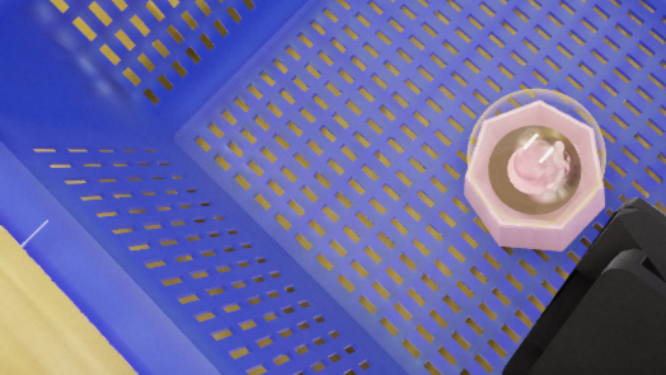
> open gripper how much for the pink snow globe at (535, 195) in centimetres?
4.2 centimeters
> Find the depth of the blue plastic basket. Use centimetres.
34.3 centimeters
